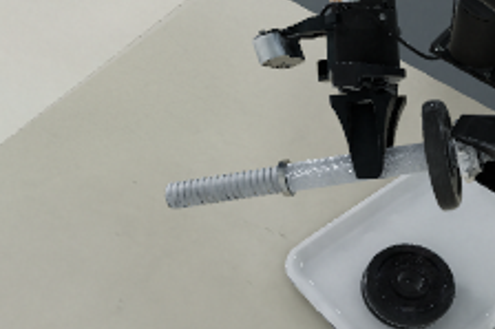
20 cm wide hole, the black plate at x=427, y=268 pass or not
Reply YES or NO.
=> YES
Now find how far the black plate at x=427, y=268 is from the silver dumbbell bar at x=213, y=186.
=> 27.2 cm
Of the silver dumbbell bar at x=213, y=186 and the black plate at x=427, y=268, which is a longer way from the camera?
=> The black plate
